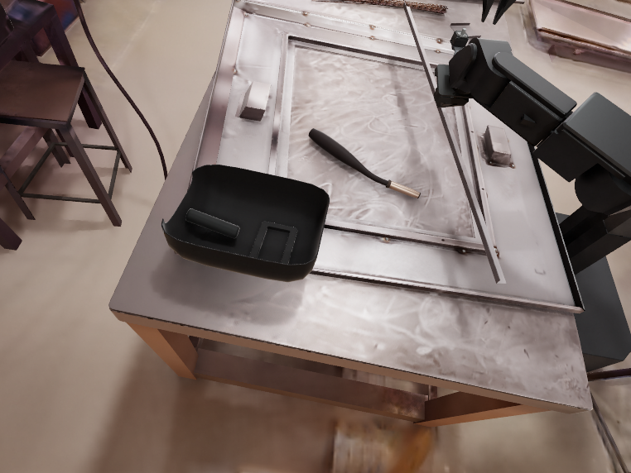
Q: How far away does the black curved shell at [241, 230] sit from the point where this was shot? Write numbers in words.
A: Seventy-seven centimetres.
Q: What depth would a depth sensor at the camera report for the long silver metal strip at [483, 231]? Write numbers in words.
A: Sixty-nine centimetres.
Q: Tell me the distance from the camera to the black welding torch at [352, 161]. Write numbers in words.
A: Ninety centimetres.
Q: Quick check: how far is the black welding torch at [352, 161] from the long silver metal strip at [483, 231]? Write numbers in words.
A: Thirty-four centimetres.
Q: From where this photo was taken, how far away is the point at [445, 155]? Write numbers in words.
A: One hundred centimetres.
Q: Between the black curved shell at [241, 230] and the point at [463, 270], how far is it? Write numbers in words.
A: Forty-seven centimetres.
Q: What is the distance between the camera and the point at [463, 270]? Write numbers in words.
A: Eighty-one centimetres.
Q: Please tell me the depth of the point at [357, 85] as seen from the camera. Write numbers in words.
A: One hundred ten centimetres.
